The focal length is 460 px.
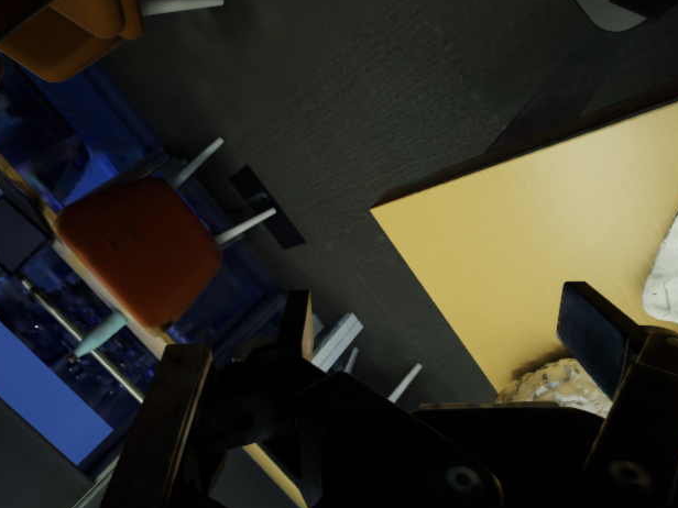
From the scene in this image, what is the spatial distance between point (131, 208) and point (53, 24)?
640 mm

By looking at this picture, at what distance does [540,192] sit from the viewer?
1.103 ft

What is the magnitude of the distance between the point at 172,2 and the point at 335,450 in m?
1.54

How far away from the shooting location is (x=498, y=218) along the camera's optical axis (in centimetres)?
37.6

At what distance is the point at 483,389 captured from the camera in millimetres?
1985

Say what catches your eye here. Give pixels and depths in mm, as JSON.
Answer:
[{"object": "dark square panel", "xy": [10, 244], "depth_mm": 1711}]

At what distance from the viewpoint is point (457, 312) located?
0.49m

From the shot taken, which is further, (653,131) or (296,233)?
(296,233)

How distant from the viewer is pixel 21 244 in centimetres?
171.1

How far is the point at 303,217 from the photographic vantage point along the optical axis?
6.508 ft

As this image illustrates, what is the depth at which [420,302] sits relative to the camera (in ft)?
6.08

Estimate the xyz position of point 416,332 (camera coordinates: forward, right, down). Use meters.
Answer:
(2.022, 0.342, 0.346)

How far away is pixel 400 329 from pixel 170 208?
111.5cm

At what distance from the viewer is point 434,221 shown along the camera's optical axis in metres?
0.42

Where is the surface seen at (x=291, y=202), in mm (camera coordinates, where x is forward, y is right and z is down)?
(1969, -206, -220)

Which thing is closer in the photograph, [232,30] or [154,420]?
[154,420]

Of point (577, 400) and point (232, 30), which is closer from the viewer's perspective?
point (577, 400)
